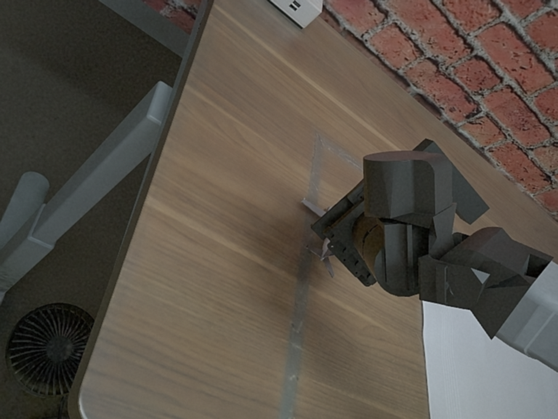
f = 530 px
What's the camera's distance to point column 441, row 100 (cm)? Number only. 105.9
depth from camera for point column 7, row 116
(in cm) Number only. 141.2
Point column 32, row 190 nearer to the lens than point column 9, row 249? Return a boolean. false
I'd like the distance from the camera to point column 405, row 341. (in cm) Number only. 73.0
Does point column 37, row 139 sit beyond the 70 cm mark from the camera? Return a boolean. true
